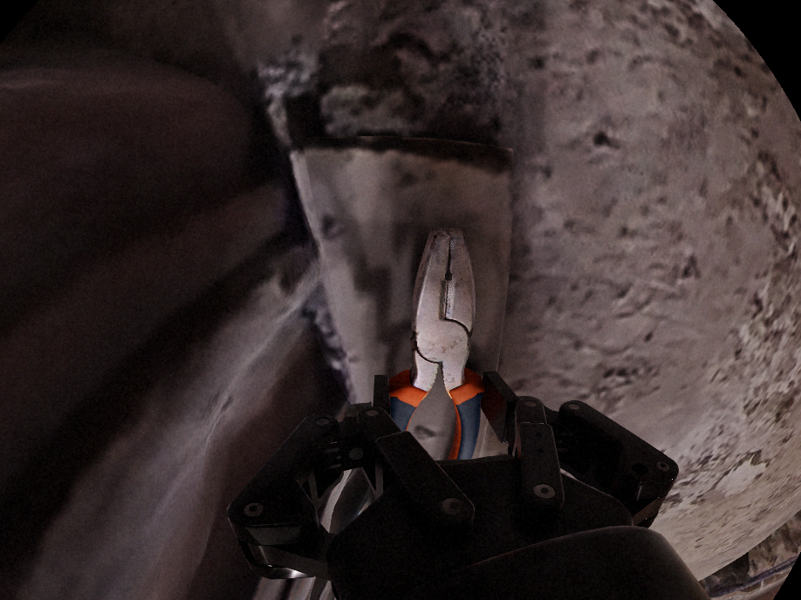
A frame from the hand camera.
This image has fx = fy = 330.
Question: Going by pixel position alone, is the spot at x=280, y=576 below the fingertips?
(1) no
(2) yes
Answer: 2

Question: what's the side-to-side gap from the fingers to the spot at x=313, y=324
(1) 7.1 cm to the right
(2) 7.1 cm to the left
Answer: 2

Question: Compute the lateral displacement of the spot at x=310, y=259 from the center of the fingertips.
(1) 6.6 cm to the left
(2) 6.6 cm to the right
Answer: 1

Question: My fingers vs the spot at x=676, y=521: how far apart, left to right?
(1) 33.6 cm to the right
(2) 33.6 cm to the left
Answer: 1

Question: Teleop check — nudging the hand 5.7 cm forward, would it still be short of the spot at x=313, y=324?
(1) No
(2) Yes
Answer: 1

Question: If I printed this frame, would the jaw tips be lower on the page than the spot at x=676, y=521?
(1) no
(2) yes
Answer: 1

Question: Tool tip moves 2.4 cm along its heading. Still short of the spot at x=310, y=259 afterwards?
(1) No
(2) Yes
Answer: 1

